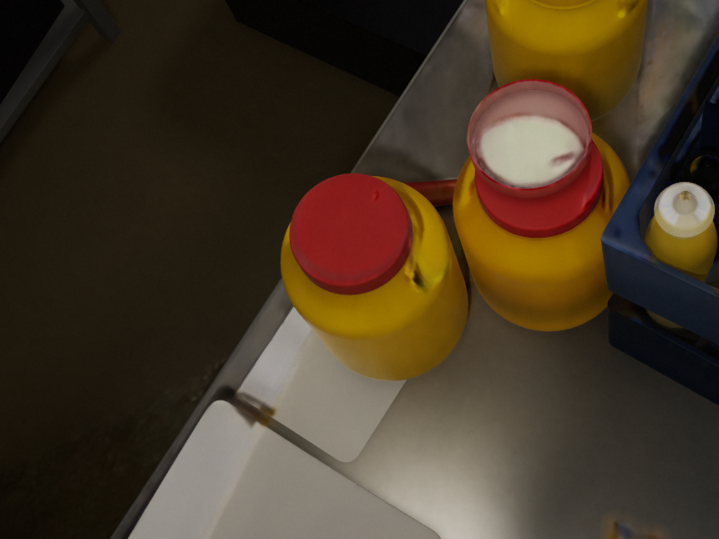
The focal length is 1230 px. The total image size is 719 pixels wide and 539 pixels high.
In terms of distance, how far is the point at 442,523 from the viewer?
118.5 cm

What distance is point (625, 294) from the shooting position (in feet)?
3.389

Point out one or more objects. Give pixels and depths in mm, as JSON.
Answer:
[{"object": "yellow jar", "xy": [435, 321], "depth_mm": 1112}]

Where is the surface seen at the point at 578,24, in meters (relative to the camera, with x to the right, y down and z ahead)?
(0.198, -0.222, 1.117)

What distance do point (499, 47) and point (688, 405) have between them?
0.387 meters

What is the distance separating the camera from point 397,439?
1222 mm

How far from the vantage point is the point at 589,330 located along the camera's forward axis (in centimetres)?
122.1

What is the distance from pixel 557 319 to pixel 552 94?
0.757 ft

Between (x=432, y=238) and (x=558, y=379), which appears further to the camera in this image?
(x=558, y=379)

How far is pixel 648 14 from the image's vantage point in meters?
1.328

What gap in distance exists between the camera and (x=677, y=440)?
1169 mm

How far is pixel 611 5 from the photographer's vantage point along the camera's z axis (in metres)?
1.117

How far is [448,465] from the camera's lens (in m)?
1.203

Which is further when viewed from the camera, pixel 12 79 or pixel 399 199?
pixel 12 79

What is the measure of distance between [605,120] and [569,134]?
28.6 cm

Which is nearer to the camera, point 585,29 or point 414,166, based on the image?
point 585,29

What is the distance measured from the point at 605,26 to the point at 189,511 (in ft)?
2.027

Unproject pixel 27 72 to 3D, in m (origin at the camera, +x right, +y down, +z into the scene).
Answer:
(-0.607, -0.361, 2.235)
